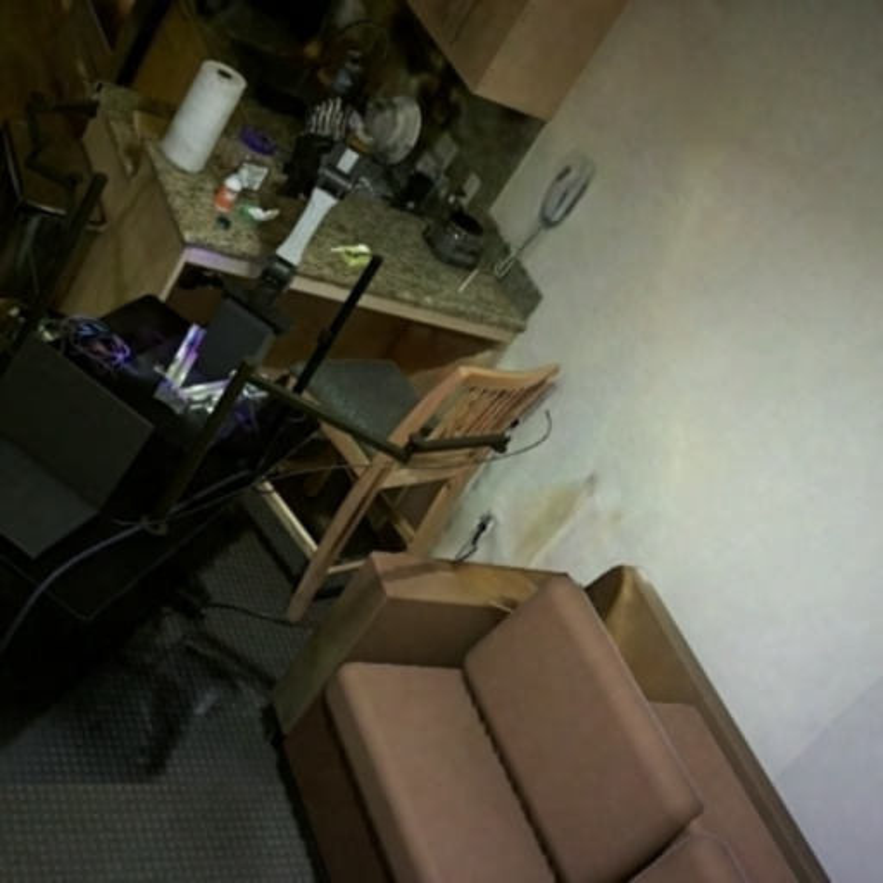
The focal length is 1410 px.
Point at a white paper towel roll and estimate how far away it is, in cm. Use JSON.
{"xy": [195, 114], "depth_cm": 386.9}
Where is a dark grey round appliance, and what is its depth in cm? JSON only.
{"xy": [461, 247], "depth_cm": 440.2}
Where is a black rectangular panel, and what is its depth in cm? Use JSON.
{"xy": [85, 450], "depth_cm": 300.6}
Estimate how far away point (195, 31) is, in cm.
527.9
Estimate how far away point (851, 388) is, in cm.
342.2
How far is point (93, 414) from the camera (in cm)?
298.8
